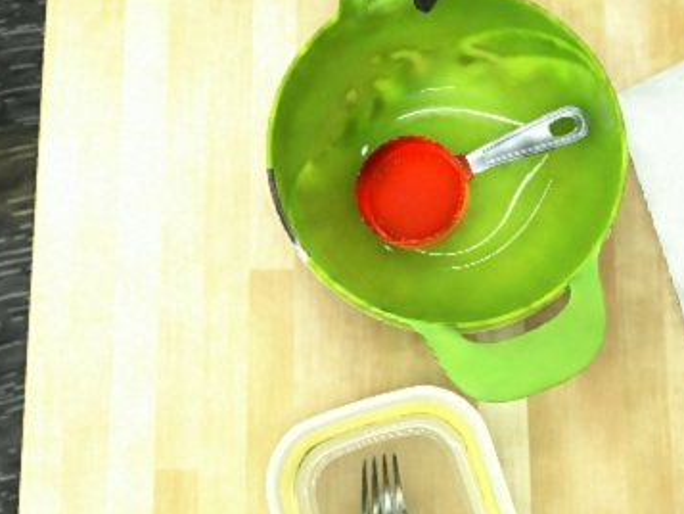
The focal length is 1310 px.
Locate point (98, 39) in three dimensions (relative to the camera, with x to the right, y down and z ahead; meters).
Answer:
(-0.148, -0.133, 0.791)

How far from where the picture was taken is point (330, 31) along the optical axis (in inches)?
27.67

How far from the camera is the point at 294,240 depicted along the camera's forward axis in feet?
2.208

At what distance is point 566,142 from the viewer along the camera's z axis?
714 mm

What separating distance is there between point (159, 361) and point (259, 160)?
0.431 ft

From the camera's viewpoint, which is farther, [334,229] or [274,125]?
[334,229]

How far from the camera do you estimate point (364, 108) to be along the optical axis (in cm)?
75.9

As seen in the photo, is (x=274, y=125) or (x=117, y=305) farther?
(x=117, y=305)

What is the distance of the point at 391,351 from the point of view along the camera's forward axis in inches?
29.48

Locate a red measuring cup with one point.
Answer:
[433, 188]

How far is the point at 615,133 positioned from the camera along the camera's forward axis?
0.689 meters

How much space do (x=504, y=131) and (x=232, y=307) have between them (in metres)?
0.188

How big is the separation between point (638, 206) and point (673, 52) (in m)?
0.096

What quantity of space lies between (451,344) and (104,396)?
0.703 feet

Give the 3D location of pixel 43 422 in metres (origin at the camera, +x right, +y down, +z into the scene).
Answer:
(-0.171, 0.095, 0.750)

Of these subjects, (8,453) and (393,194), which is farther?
(8,453)

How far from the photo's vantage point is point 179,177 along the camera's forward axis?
773 millimetres

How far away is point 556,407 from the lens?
739 mm
